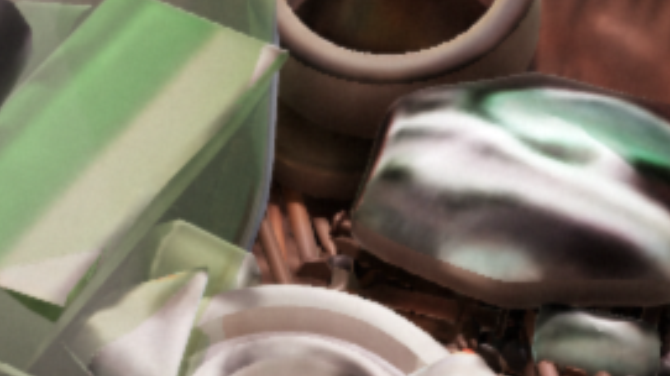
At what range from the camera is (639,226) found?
69.6 cm

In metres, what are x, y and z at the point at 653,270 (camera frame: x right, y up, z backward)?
(0.045, -0.012, -0.698)

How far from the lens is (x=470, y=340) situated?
0.70 meters

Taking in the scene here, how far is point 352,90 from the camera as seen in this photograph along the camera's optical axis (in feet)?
2.35

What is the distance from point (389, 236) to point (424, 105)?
20 mm

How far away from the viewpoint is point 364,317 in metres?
0.68

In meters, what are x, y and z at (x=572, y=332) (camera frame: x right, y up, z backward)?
(0.033, -0.020, -0.698)

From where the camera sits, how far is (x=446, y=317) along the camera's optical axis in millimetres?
708

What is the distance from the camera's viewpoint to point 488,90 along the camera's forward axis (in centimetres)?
70.8

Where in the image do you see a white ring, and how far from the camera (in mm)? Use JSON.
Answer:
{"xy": [263, 364], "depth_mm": 674}

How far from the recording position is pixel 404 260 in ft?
2.30

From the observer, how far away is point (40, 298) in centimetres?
66.2
